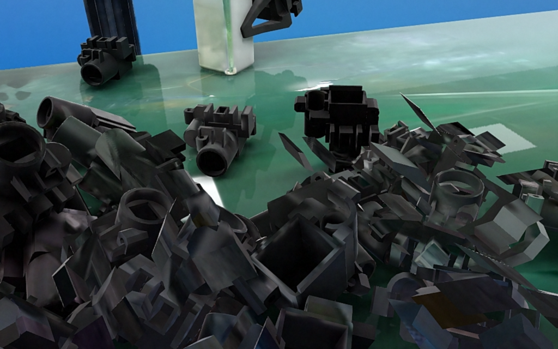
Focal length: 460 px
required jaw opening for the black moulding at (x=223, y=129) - 5.6 centimetres.
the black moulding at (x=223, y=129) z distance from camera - 37.3 centimetres.
